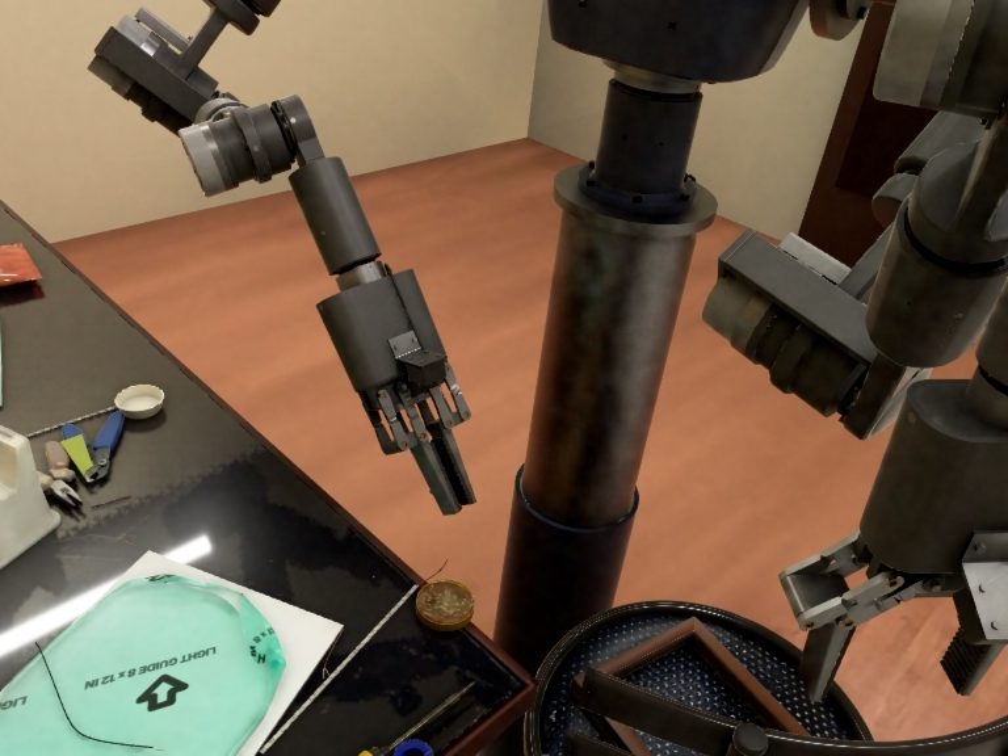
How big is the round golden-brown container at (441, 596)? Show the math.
Physical size ≈ 5.2 cm
Opposite edges: (416, 605), (474, 605)
Size in the image = 474 − 416 = 58 px
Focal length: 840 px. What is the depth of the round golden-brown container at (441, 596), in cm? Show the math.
Distance from the camera = focal length × physical size ÷ size in the image = 840 × 5.2 ÷ 58 = 75.3 cm
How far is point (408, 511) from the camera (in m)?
2.26
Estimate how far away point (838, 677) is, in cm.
194.1
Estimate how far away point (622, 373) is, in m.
1.00
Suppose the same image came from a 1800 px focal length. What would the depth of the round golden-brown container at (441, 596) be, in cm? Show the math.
Distance from the camera = focal length × physical size ÷ size in the image = 1800 × 5.2 ÷ 58 = 161.4 cm
